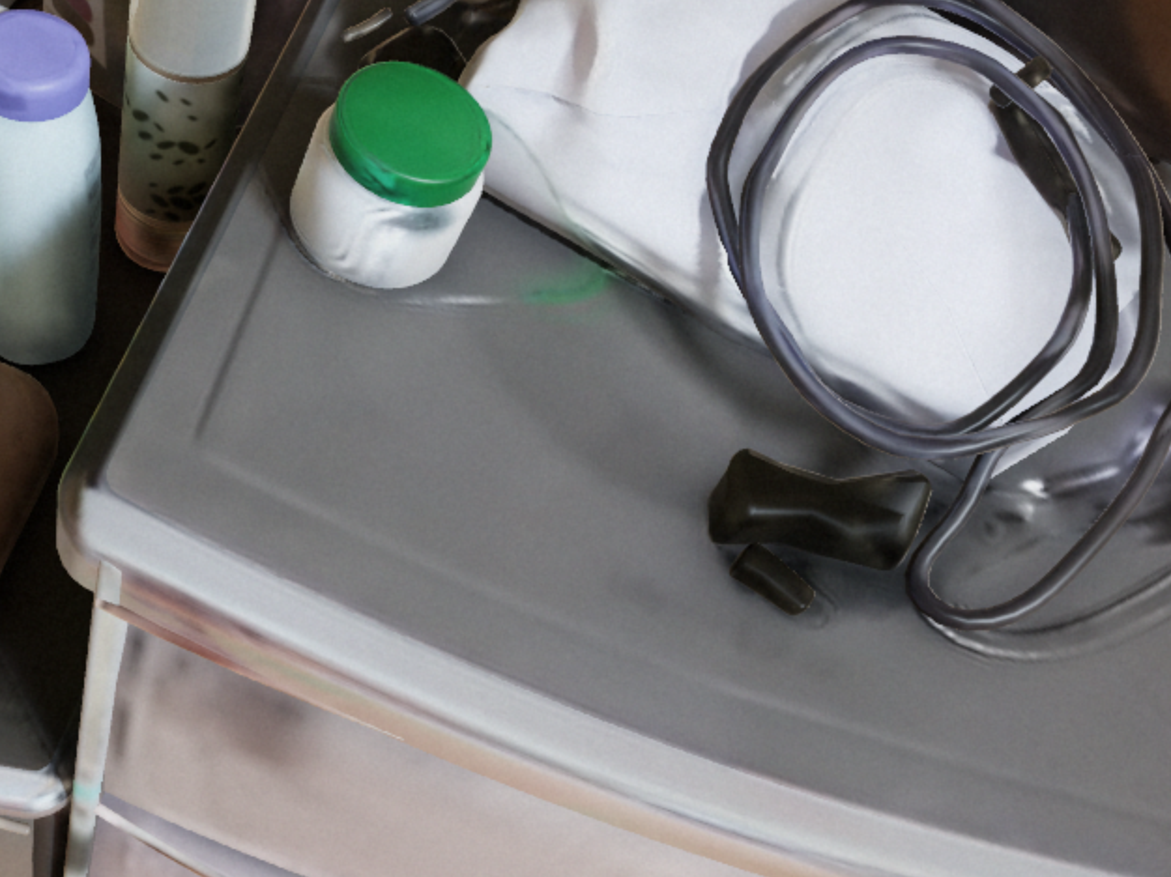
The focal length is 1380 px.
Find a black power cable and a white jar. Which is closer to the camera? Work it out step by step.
Black power cable: at (1026, 120), depth ≈ 45.7 cm
White jar: at (341, 227), depth ≈ 37.9 cm
Depths: 37.9 < 45.7
Closer to the camera: white jar
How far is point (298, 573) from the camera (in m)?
0.35
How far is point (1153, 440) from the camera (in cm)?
41.7
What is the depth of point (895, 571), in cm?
40.5
